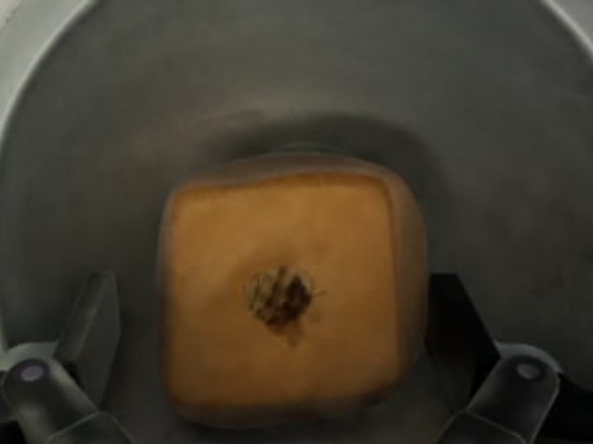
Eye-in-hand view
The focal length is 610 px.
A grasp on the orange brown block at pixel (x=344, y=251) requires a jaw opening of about 6.7 centimetres.
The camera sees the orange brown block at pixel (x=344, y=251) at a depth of 14.2 centimetres.
